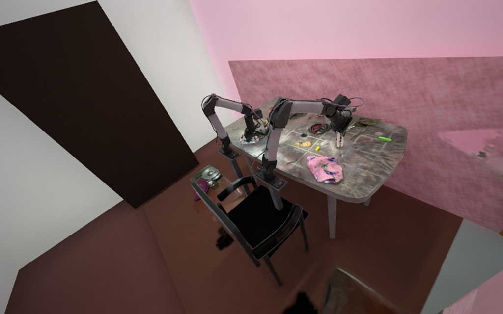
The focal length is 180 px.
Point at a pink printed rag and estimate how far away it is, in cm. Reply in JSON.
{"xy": [319, 170], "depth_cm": 101.7}
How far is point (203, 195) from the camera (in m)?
1.001
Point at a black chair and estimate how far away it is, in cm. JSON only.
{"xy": [250, 229], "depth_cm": 125.9}
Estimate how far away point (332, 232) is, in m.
1.387
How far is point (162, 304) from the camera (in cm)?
148.8
